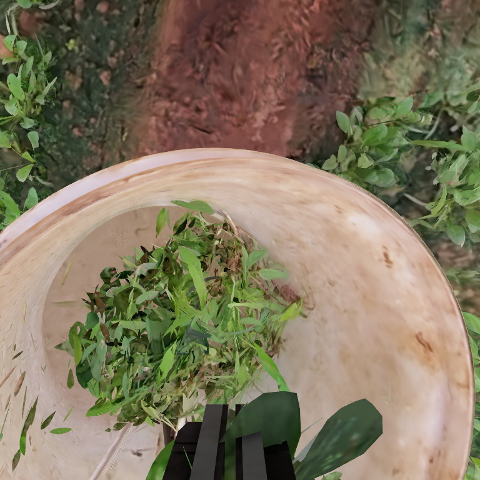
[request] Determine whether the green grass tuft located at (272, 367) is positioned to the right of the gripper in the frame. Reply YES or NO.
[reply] YES
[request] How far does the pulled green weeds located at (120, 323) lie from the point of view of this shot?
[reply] Roughly 34.4 cm from the viewpoint.
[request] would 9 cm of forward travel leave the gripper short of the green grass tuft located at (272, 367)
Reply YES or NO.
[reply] YES
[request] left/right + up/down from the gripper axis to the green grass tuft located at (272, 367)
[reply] Go 3.1 cm right and 6.2 cm down.
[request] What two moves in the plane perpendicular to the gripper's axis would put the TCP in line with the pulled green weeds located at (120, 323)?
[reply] Go 10.4 cm left and 2.6 cm down.
